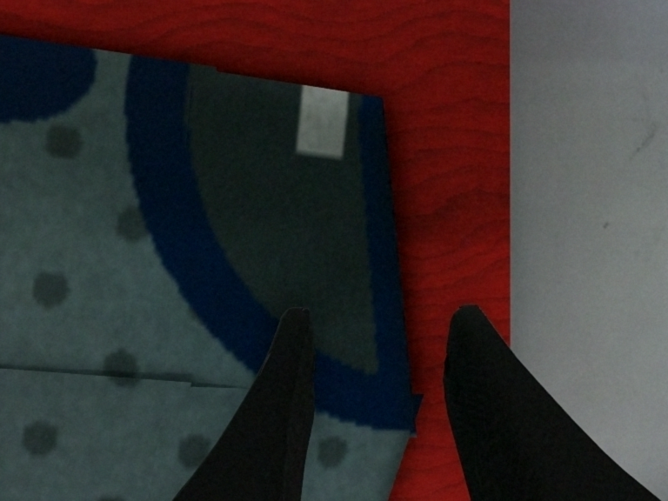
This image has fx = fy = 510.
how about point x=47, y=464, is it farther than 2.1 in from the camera Yes.
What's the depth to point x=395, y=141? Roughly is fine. Roughly 6 in.
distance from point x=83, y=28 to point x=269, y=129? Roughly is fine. Roughly 2 in.
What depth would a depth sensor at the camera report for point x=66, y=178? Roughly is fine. Roughly 5 in.
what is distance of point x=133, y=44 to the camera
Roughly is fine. Roughly 5 in.
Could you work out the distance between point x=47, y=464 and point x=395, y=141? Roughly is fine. Roughly 5 in.
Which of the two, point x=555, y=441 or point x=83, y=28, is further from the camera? Point x=83, y=28.
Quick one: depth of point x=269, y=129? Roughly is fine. Roughly 5 in.
